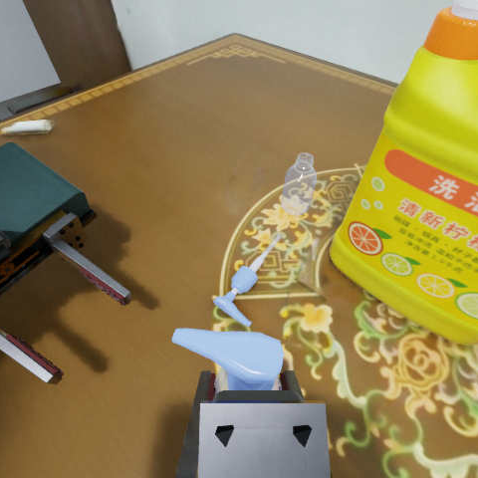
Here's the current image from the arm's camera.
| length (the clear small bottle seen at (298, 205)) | 2.9 inches |
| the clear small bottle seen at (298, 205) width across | 1.3 inches |
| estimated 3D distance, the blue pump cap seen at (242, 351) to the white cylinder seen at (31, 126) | 20.6 inches |
